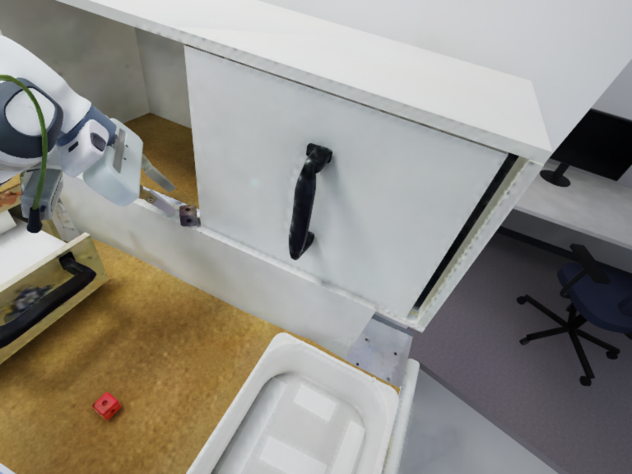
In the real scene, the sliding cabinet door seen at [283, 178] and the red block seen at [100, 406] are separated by 22.4 inches, point to point.
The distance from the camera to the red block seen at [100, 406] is 25.6 inches.
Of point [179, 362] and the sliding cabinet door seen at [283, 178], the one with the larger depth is point [179, 362].
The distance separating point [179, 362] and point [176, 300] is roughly 6.9 inches.
